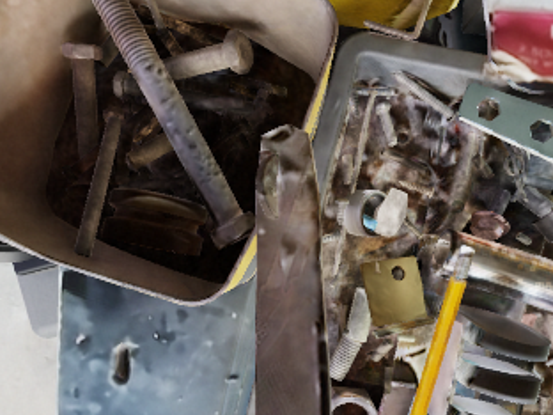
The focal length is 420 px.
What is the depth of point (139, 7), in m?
0.232
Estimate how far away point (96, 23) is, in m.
0.222
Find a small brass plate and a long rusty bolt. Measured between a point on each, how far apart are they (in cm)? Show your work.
Small brass plate: at (381, 286), depth ≈ 24.1 cm
Long rusty bolt: at (192, 160), depth ≈ 20.7 cm
Gap in the image plane ≈ 12.0 cm
Depth gap = 24.1 − 20.7 = 3.4 cm
Distance = √(gap in the image plane² + depth gap²) = √(12.0² + 3.4²) = 12.5 cm
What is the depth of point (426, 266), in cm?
24.9
